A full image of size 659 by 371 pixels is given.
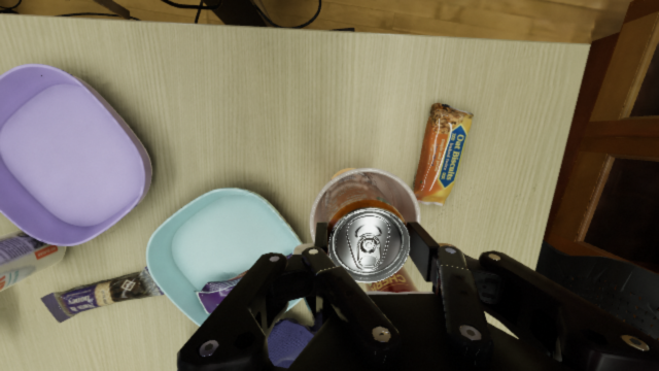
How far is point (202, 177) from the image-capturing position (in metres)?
0.306

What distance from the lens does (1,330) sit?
34.9cm

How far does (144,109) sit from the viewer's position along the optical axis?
0.941ft

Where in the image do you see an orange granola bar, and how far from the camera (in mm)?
(437, 156), 283 mm

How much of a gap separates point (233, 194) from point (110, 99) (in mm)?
179

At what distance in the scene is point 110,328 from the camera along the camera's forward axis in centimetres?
35.2

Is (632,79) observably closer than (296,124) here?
No

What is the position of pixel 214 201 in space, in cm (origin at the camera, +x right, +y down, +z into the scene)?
(-14.8, 2.1, 30.8)

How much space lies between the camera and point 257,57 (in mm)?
277

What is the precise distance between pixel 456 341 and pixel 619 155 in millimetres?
1147

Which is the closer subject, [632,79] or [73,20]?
[73,20]

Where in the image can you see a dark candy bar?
[118,285]

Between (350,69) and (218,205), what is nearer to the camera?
(350,69)

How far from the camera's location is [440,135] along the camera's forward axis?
0.918 feet

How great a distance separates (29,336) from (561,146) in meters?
0.791

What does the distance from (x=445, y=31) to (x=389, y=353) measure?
1150 mm

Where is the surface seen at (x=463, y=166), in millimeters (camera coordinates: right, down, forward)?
(174, -25, 310)

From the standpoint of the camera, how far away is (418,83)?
28.7cm

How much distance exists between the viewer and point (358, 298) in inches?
3.19

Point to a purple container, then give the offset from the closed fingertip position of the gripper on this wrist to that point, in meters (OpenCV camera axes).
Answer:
(92, 154), offset (-0.315, -0.072, 0.122)
